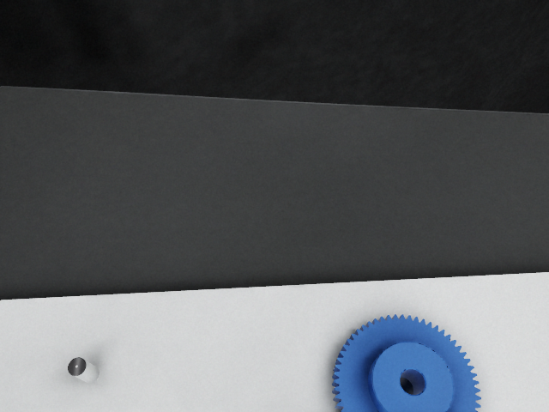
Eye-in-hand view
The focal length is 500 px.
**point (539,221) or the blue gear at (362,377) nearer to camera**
blue gear at (362,377)

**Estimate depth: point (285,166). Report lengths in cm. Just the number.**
29.2

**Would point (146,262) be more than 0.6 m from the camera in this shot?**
no

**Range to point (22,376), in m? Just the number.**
0.229

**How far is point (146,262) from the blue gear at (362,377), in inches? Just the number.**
4.9

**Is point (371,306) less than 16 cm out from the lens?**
no

